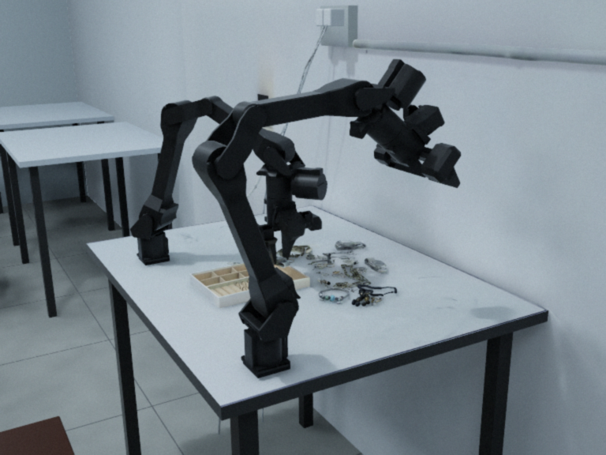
1. distance from camera to the spot at pixel (145,339)?
A. 289 centimeters B. 586 centimeters
A
2. What's the depth of the spot at pixel (85,362) in this frame?
A. 909 centimeters B. 147 centimeters C. 495 centimeters D. 270 centimeters
D
3. How far off is the spot at pixel (273,159) from whoever took this picture?
A. 141 centimeters B. 66 centimeters C. 31 centimeters D. 303 centimeters
A
4. Estimate the camera's range to the spot at pixel (342,445).
A. 422 centimeters B. 57 centimeters C. 216 centimeters D. 111 centimeters
C
5. Could you estimate how far the spot at pixel (154,362) is from the camera?
A. 819 centimeters B. 269 centimeters C. 154 centimeters D. 470 centimeters
B
